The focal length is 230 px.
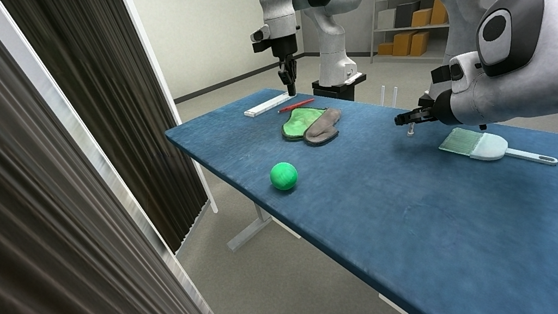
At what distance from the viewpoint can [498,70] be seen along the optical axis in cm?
32.8

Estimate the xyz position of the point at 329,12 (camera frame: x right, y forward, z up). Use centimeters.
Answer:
(20.2, 91.2, 58.1)

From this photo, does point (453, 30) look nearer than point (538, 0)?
No

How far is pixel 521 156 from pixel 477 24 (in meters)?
0.359

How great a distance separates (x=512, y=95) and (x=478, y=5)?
1.580ft

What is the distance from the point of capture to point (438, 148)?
1.844 feet

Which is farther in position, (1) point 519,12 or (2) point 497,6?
(2) point 497,6

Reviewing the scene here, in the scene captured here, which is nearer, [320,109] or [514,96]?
[514,96]

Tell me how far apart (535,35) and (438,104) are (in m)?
0.175

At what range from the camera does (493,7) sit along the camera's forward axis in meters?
0.325

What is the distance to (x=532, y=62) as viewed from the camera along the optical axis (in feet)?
0.968

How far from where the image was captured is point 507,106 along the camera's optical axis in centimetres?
33.3

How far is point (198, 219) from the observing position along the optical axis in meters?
1.342

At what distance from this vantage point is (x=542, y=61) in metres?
0.285

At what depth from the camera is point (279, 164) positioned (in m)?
0.514

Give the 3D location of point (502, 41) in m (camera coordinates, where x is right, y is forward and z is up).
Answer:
(0.307, 0.312, 0.158)

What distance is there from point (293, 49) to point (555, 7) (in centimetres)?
48.4

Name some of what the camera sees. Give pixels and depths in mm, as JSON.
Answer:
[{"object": "hand brush", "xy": [496, 148], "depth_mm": 517}, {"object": "green ball", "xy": [288, 174], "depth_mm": 496}, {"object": "long white slab", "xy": [271, 103], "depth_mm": 1006}]
